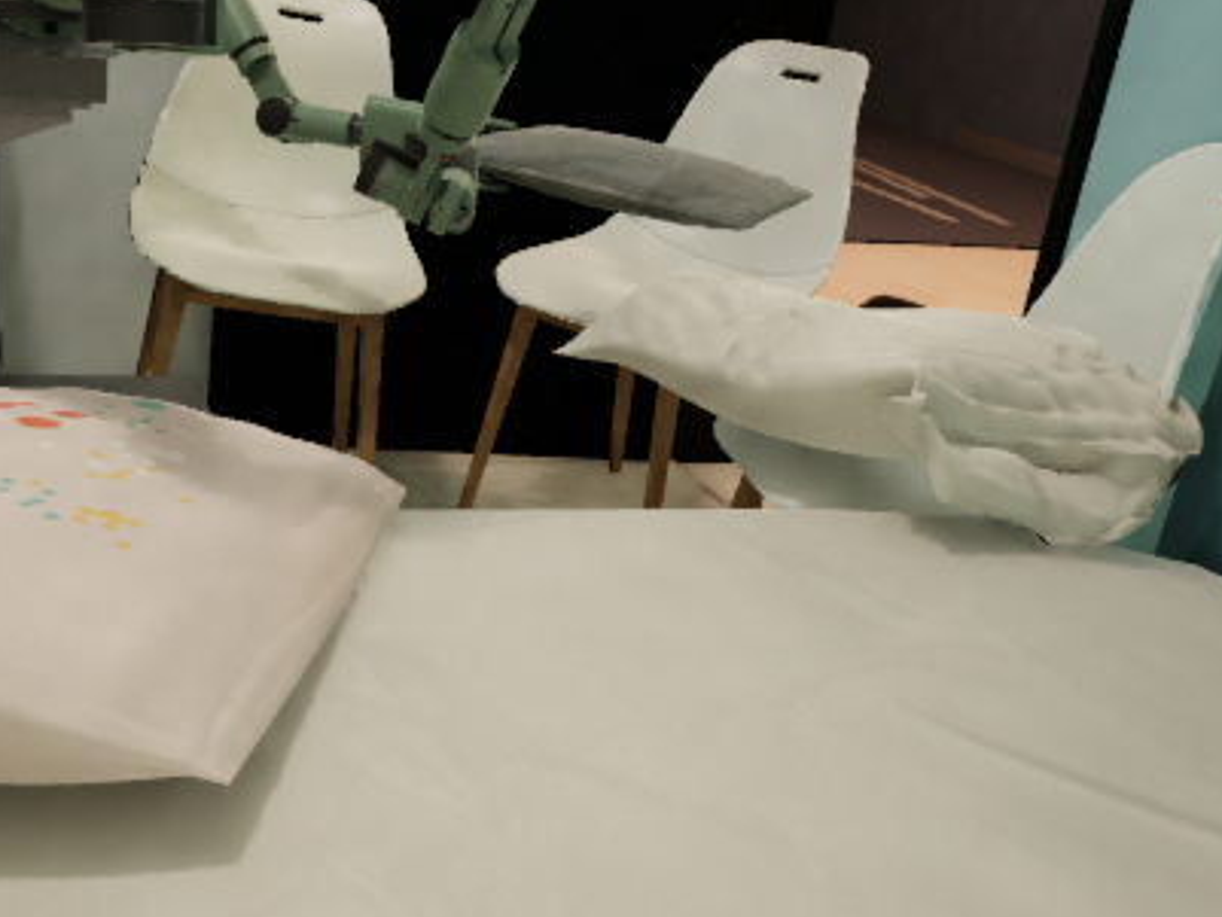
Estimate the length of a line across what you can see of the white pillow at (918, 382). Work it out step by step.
Real size ~ 58.4 cm
Endpoints: (655, 280), (1169, 480)
Apparent size = sqrt((1169 - 655)**2 + (480 - 280)**2) = 552 px
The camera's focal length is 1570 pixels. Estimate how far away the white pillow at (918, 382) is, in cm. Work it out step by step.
Distance from the camera = focal length * real size / apparent size = 1570 * 58.4 / 552 = 166.1 cm
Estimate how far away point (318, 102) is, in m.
2.54
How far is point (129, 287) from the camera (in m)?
2.69
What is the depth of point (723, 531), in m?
1.41
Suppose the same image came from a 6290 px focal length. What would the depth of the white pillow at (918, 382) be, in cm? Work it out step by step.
Distance from the camera = focal length * real size / apparent size = 6290 * 58.4 / 552 = 665.5 cm
